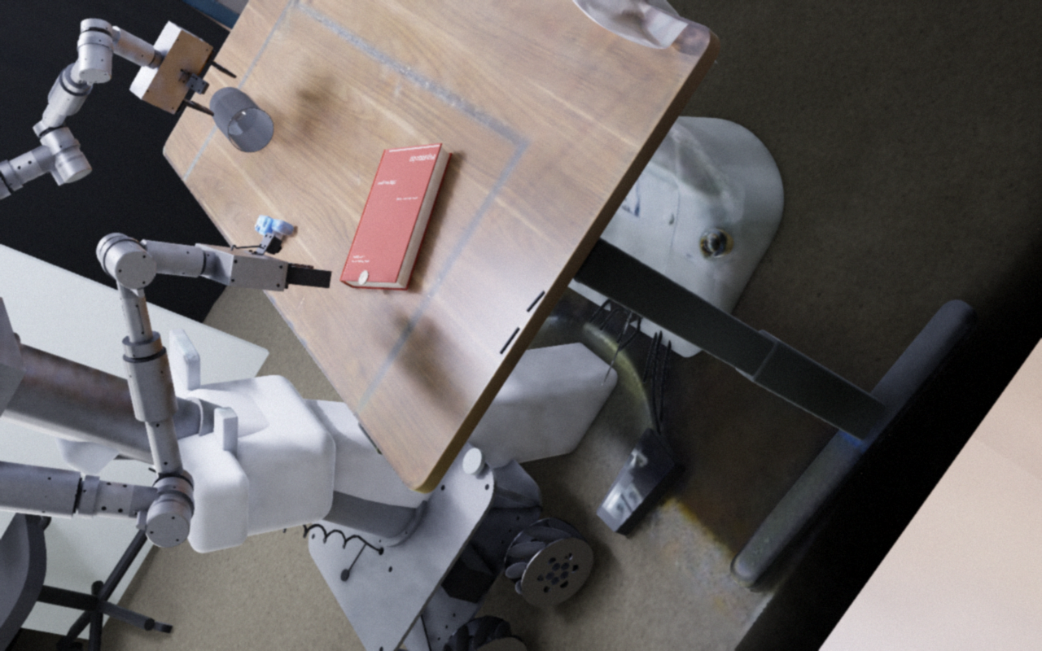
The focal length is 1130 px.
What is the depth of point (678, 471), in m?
2.359
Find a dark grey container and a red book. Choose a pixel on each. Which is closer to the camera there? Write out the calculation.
Dark grey container: at (250, 115), depth ≈ 239.5 cm
Red book: at (394, 183), depth ≈ 183.1 cm
Depths: 183.1 < 239.5
Closer to the camera: red book
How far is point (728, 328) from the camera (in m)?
1.766
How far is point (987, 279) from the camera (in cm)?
204.0
